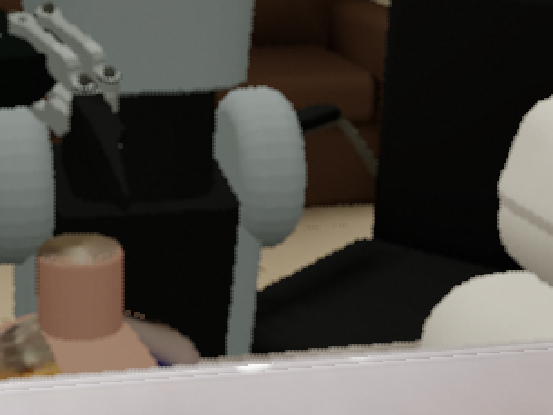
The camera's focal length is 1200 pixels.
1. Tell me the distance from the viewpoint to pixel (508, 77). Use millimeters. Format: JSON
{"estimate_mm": 329}
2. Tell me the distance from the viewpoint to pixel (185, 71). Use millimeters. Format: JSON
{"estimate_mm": 301}
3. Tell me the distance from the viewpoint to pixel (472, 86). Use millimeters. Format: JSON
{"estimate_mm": 326}
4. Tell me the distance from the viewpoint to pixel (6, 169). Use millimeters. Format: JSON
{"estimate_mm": 294}
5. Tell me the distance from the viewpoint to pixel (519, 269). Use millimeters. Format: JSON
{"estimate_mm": 350}
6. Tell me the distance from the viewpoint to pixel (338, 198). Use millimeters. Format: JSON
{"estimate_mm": 325}
